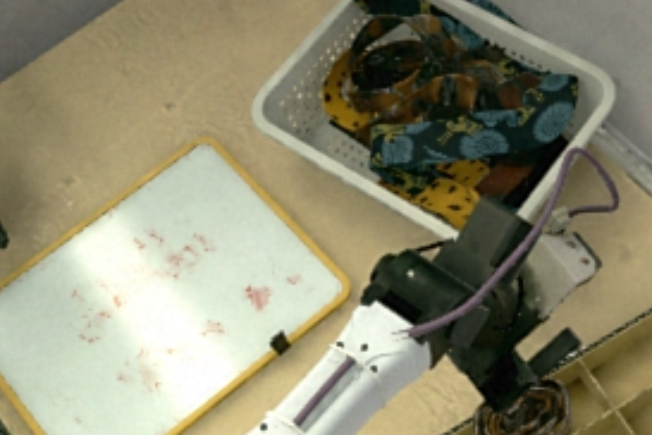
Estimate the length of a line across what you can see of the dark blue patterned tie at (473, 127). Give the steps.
Physical size ≈ 24.6 cm
Edge pixels: (379, 178), (574, 74)
Size in the image = √((574 − 379)² + (178 − 74)²) = 221 px
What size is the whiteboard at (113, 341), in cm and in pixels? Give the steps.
Physical size ≈ 36.0 cm
Edge pixels: (19, 413), (286, 212)
Size in the image = √((286 − 19)² + (413 − 212)²) = 334 px
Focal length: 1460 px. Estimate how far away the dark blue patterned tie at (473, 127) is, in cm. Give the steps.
Depth = focal length × physical size ÷ size in the image = 1460 × 24.6 ÷ 221 = 162.5 cm
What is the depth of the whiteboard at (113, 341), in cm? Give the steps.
Depth = focal length × physical size ÷ size in the image = 1460 × 36.0 ÷ 334 = 157.4 cm
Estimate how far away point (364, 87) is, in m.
1.722
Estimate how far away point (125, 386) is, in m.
1.571
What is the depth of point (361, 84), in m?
1.725
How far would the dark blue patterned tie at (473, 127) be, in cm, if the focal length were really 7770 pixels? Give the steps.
Depth = focal length × physical size ÷ size in the image = 7770 × 24.6 ÷ 221 = 864.9 cm
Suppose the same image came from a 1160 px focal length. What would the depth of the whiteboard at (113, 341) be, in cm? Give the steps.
Depth = focal length × physical size ÷ size in the image = 1160 × 36.0 ÷ 334 = 125.0 cm
